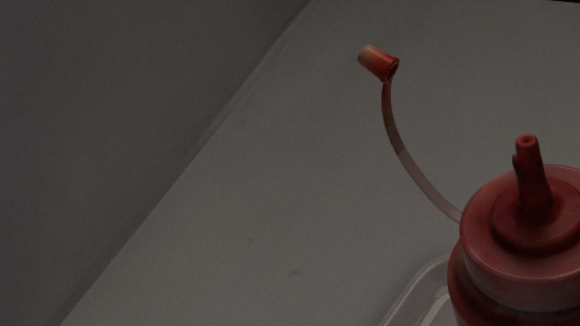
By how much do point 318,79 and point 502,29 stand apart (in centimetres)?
13.2

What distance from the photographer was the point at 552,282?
333 mm

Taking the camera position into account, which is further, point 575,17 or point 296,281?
point 575,17

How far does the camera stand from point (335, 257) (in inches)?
24.52

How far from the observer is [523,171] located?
0.331m

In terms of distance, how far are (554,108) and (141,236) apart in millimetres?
275

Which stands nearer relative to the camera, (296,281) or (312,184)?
(296,281)

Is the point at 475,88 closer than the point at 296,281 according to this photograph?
No

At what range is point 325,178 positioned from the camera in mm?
673

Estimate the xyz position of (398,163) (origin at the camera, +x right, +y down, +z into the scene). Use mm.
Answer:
(68, 0, 665)

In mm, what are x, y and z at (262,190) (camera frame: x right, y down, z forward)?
(-18, 18, 682)

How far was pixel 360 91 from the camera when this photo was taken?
725 mm

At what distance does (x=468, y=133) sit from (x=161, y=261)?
20.9 cm

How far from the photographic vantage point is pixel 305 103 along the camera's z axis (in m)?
0.732

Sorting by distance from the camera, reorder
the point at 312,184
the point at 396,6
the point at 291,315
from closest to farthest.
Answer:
the point at 291,315
the point at 312,184
the point at 396,6

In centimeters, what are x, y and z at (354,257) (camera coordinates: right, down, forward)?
(3.8, 5.6, 61.9)

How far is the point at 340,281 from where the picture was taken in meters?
0.609

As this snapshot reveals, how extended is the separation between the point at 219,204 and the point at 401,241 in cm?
13.1

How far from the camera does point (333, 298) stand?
0.601m

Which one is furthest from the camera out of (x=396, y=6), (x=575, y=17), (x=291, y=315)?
(x=396, y=6)

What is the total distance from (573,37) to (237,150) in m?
0.237

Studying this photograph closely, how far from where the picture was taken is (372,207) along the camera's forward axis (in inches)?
25.34

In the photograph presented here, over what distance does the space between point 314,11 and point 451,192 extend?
235mm
